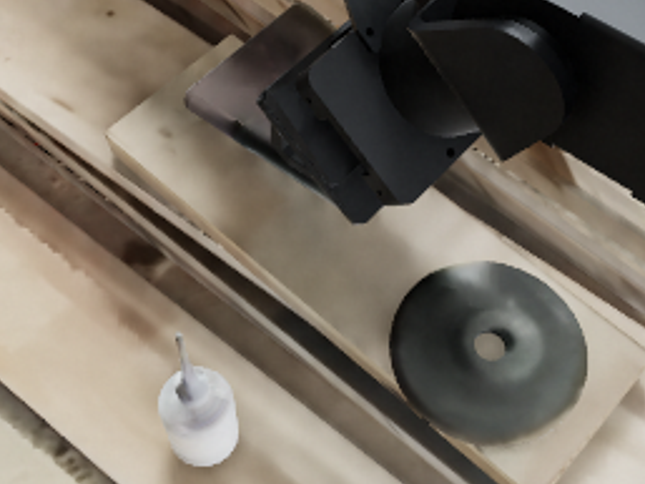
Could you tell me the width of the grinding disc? approx. 10.3 centimetres
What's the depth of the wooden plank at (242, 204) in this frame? approx. 48.5 centimetres
